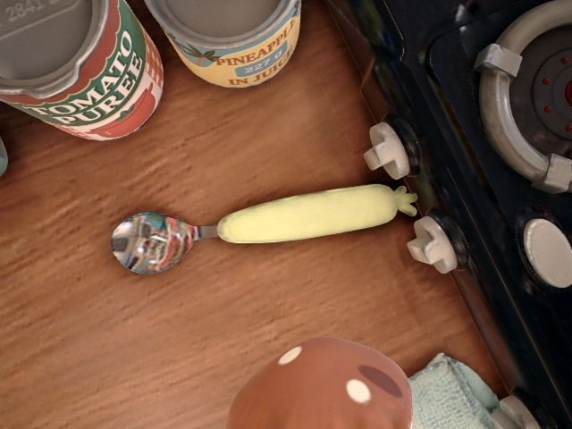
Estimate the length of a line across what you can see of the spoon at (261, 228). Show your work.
True size ≈ 14.9 cm
Edges: (110, 247), (416, 209)
Size in pixels = √((416 − 110)² + (247 − 209)²) = 308 px
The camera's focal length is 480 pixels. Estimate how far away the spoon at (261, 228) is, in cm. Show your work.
Distance = focal length × true size ÷ size in pixels = 480 × 14.9 ÷ 308 = 23.2 cm
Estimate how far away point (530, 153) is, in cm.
18.9
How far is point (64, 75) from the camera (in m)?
0.166
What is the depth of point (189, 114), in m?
0.245
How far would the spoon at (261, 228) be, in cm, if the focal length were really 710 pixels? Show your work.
Distance = focal length × true size ÷ size in pixels = 710 × 14.9 ÷ 308 = 34.3 cm
